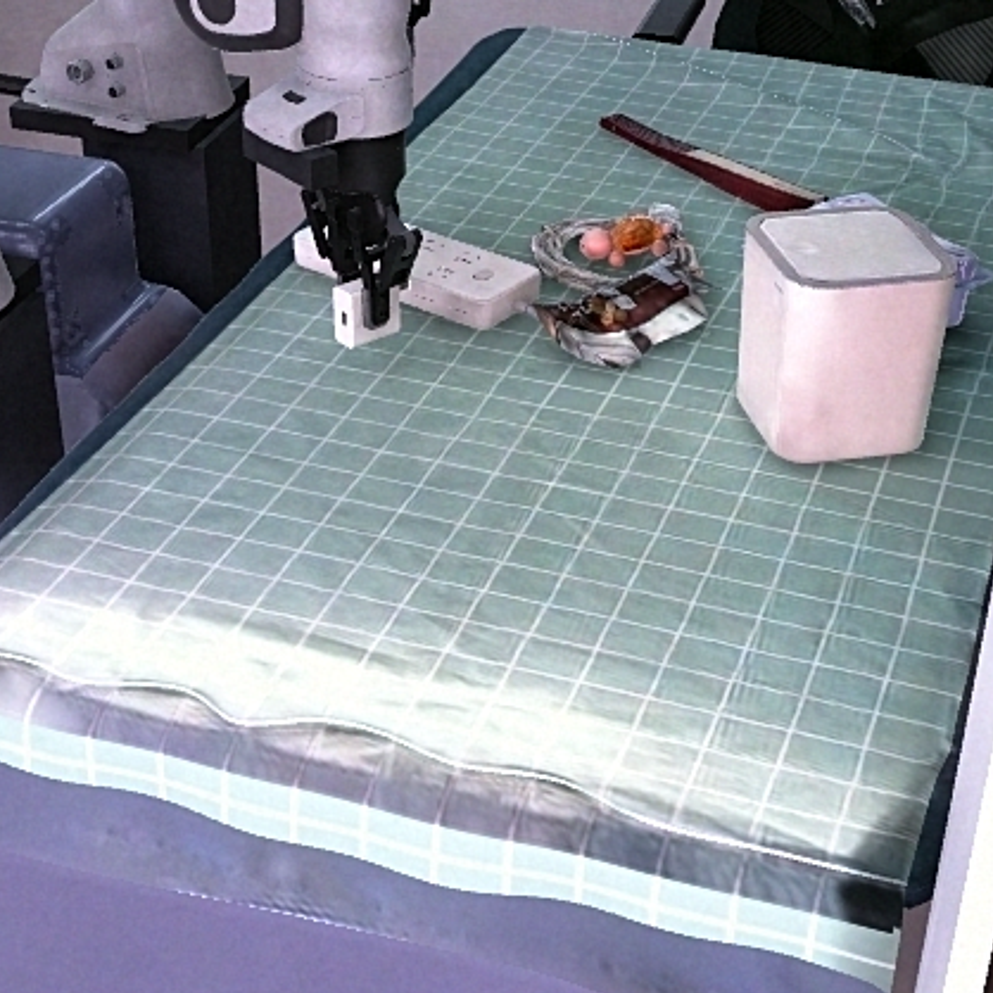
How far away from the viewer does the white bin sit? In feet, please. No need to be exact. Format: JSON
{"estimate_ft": 5}
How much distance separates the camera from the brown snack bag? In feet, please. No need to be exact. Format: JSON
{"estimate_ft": 6}
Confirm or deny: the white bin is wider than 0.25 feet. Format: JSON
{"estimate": true}
